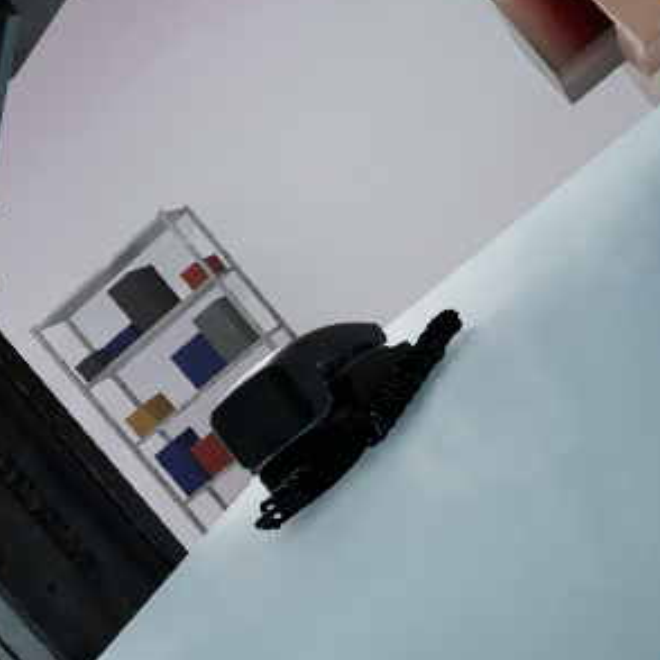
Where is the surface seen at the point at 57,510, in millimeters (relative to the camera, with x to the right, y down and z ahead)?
(-208, 138, 838)

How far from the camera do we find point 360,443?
0.534 meters

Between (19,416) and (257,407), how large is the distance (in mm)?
398

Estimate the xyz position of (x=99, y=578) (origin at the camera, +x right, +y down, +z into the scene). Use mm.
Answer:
(-167, 181, 796)

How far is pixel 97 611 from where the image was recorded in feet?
2.674

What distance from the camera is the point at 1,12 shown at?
693mm

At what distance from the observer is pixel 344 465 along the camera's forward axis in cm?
52.0

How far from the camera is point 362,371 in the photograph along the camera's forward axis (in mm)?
594

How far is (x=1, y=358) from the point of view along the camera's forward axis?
83.5 cm

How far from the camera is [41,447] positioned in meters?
0.853

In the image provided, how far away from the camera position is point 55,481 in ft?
2.788

